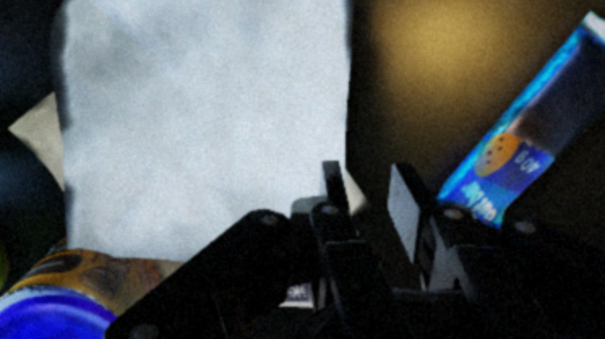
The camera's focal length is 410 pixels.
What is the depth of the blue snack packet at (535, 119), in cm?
24.0
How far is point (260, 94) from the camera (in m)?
0.242
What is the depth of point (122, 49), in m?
0.232
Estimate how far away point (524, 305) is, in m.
0.082
